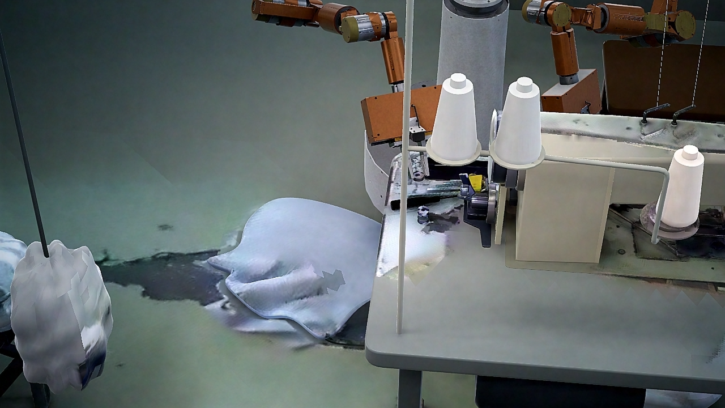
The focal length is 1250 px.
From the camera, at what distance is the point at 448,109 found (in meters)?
1.799

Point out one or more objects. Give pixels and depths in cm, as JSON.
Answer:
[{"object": "dark bobbin winder", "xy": [480, 213], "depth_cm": 235.3}, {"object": "black screwdriver", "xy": [421, 199], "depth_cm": 238.2}]

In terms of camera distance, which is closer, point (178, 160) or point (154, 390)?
point (154, 390)

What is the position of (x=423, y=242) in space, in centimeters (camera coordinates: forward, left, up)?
(231.5, -11.4, -7.1)

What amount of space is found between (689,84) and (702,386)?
1.359m

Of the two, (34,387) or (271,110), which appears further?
(271,110)

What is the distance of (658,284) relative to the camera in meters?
2.233

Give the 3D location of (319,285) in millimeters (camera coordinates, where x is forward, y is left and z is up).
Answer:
(3269, 112, -213)

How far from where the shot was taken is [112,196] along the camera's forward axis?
3640 mm

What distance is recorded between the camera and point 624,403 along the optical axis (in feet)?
7.291

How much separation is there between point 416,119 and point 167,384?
1.137m

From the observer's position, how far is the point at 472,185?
241.7 centimetres

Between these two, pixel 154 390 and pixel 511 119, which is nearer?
pixel 511 119

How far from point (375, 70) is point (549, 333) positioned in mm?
2126

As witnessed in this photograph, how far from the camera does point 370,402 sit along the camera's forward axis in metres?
3.055

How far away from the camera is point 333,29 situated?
2.464 meters

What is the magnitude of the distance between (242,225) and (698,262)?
158.9 cm

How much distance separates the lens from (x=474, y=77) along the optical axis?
3.075 metres
